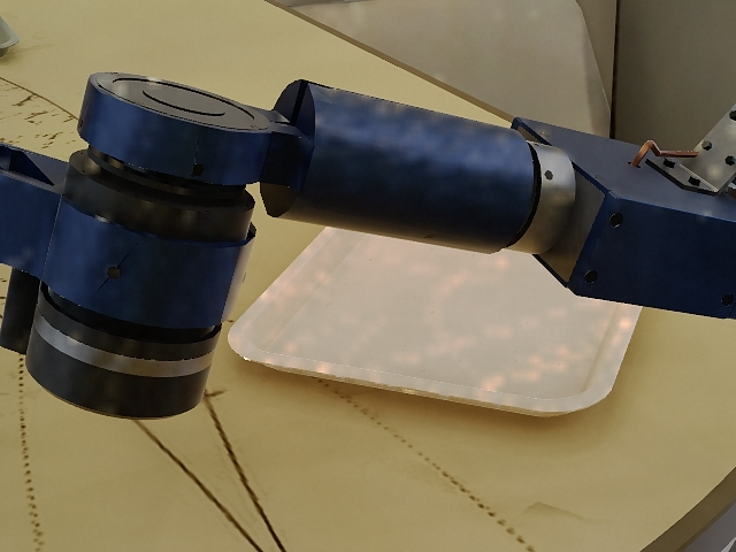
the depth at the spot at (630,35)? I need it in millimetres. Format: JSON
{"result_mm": 2060}
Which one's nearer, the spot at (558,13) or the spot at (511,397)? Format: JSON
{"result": "spot at (511,397)"}
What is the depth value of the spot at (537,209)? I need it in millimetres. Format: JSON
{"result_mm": 420}
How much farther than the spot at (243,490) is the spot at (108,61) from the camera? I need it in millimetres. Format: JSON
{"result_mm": 667}
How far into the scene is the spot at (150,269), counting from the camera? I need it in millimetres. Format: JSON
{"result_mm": 359}
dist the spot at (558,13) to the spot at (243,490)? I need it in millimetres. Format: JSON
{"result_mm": 1628}
